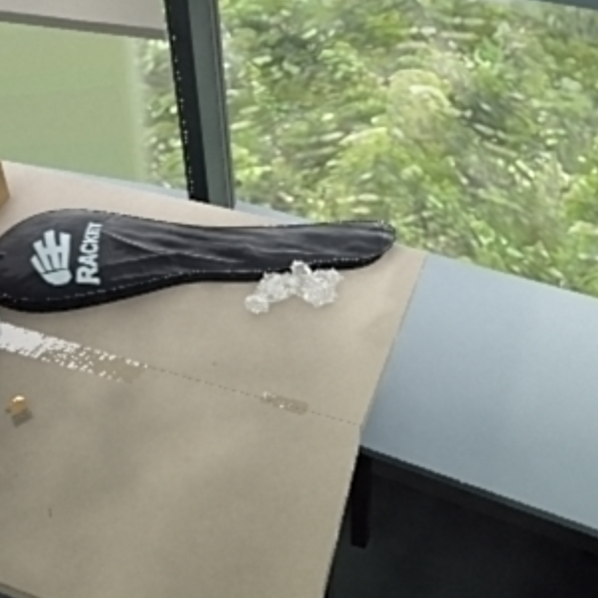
(1) Which one is more in the foreground, the black racket bag at (74, 251) or the surface at (567, 559)?
Solution: black racket bag at (74, 251)
(2) Please compare the surface at (410, 525) and the clear crumpled plastic wrap at (312, 291) and say which is nearer to the camera.
Solution: clear crumpled plastic wrap at (312, 291)
(3) Which one is farther, camera-wise: the surface at (446, 402) or the surface at (153, 350)?
Solution: surface at (446, 402)
